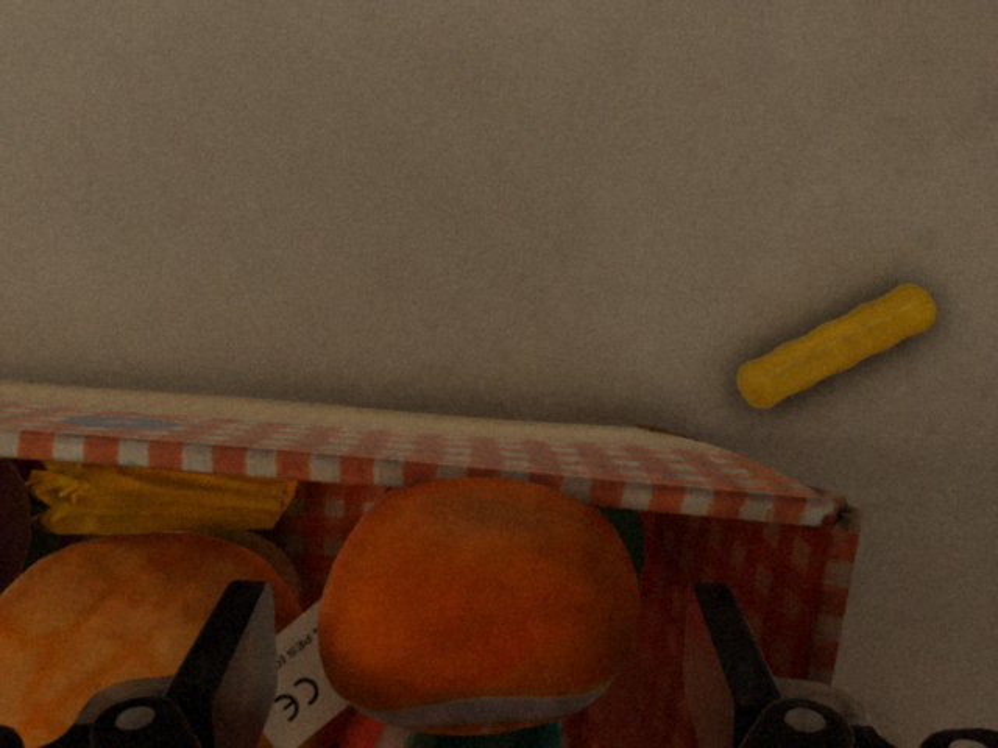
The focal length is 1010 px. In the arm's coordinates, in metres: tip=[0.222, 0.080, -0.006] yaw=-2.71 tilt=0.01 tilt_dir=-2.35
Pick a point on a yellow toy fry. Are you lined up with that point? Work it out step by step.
Yellow toy fry: pixel (771, 384)
Where the gripper would land: (479, 543)
Gap right in the image ≈ 0.075 m
Gap up in the image ≈ 0.017 m
Image right, in the arm's axes = (cos(yaw), sin(yaw)) = (cos(-2.71), sin(-2.71)) = (-0.908, -0.418)
Image up, in the arm's axes = (-sin(yaw), cos(yaw)) = (0.418, -0.908)
Move = gap right * image right + gap up * image up = 0.075 * (-0.908, -0.418) + 0.017 * (0.418, -0.908) = (-0.061, -0.047) m
New position = tip + move = (0.222, 0.080) + (-0.061, -0.047) = (0.161, 0.033) m
Distance to move = sqrt((-0.061)^2 + (-0.047)^2) = 0.077 m
Lined up (within 0.02 m)? 0.077 >= 0.02, so no
